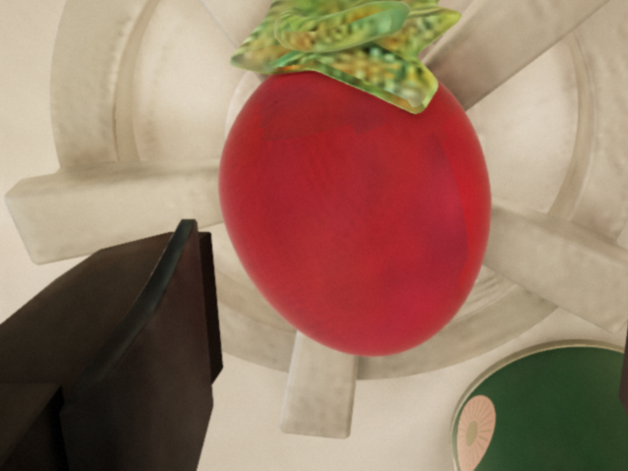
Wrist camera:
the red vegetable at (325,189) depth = 10.5 cm.
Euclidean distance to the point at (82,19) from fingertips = 9.5 cm.
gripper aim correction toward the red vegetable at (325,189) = Left: 1.4 cm; up: 1.0 cm.
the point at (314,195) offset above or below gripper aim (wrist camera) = Up: 0.9 cm.
